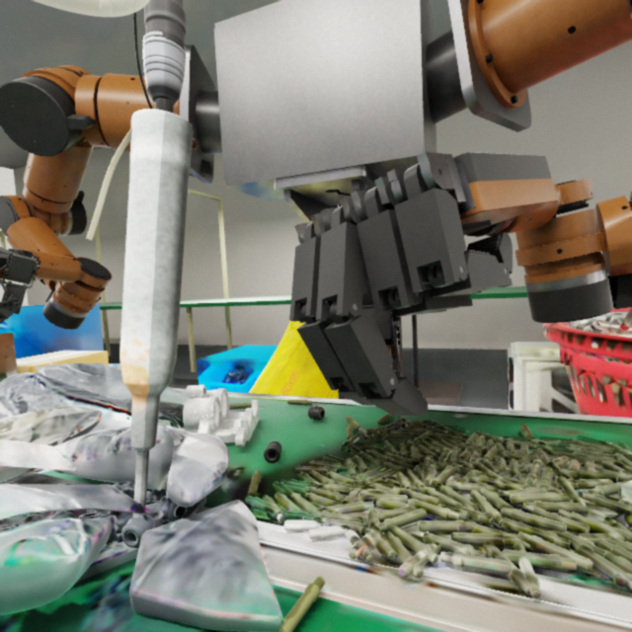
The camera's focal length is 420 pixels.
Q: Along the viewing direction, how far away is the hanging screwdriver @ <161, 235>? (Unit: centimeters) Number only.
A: 24.7
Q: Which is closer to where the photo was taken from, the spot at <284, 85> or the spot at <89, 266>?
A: spot at <284, 85>
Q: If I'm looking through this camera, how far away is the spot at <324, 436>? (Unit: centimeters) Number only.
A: 39.8
